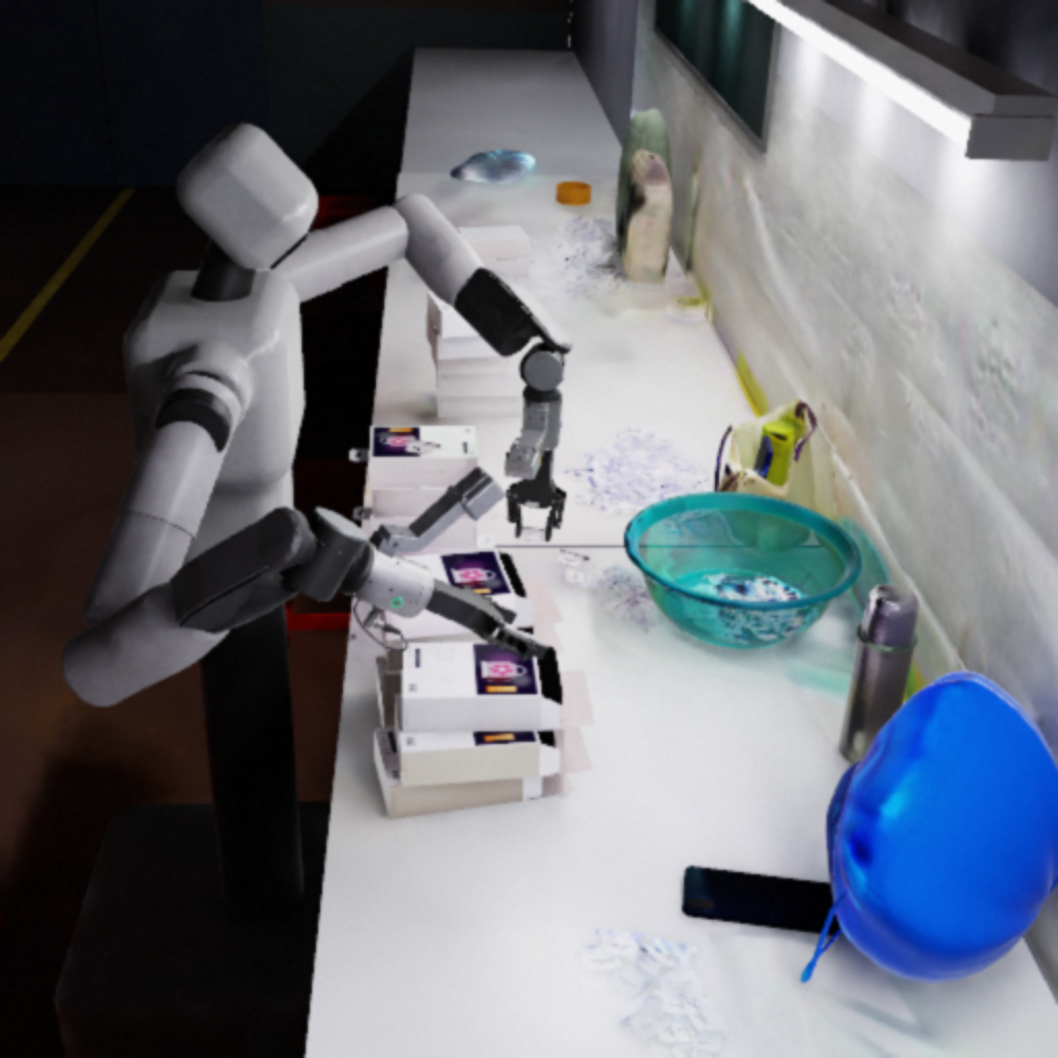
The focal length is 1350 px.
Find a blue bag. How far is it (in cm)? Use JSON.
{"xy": [970, 883], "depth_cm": 126.6}
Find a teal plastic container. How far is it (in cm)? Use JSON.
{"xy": [720, 540], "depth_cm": 212.8}
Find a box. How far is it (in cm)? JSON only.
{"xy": [525, 753], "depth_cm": 157.6}
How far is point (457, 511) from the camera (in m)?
1.364
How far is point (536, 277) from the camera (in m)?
3.416
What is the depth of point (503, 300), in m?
1.973
